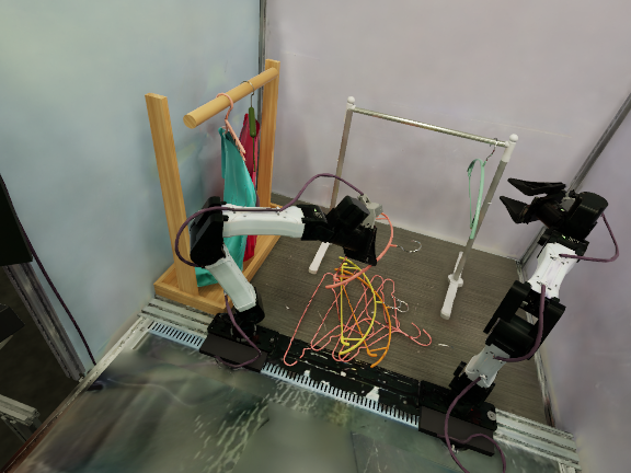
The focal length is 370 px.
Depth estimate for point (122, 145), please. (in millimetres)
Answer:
approximately 845 mm
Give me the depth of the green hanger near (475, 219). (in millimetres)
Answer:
approximately 976 mm
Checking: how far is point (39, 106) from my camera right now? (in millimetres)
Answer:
approximately 641 mm
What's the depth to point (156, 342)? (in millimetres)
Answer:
approximately 1016 mm
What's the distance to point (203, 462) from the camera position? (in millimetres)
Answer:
approximately 803 mm
